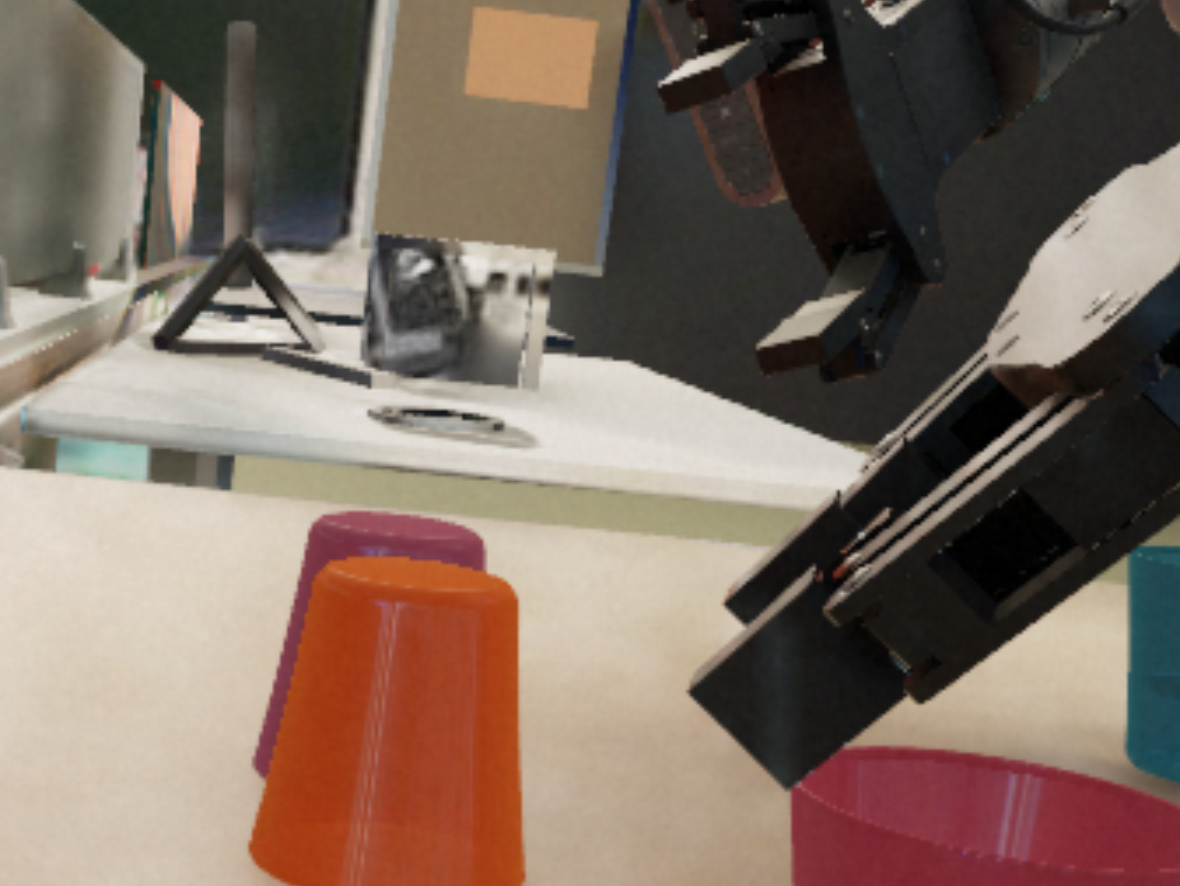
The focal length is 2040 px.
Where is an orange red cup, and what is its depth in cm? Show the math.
Pixel: (411, 684)
Edges: (277, 733), (517, 733)
Apparent span = 517 - 277 = 240 px
True span ≈ 6.3 cm
Depth = focal length × true span / apparent span = 2040 × 6.3 / 240 = 53.5 cm
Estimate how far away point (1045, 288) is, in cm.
25.4
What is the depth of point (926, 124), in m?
0.543
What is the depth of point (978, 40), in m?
0.580
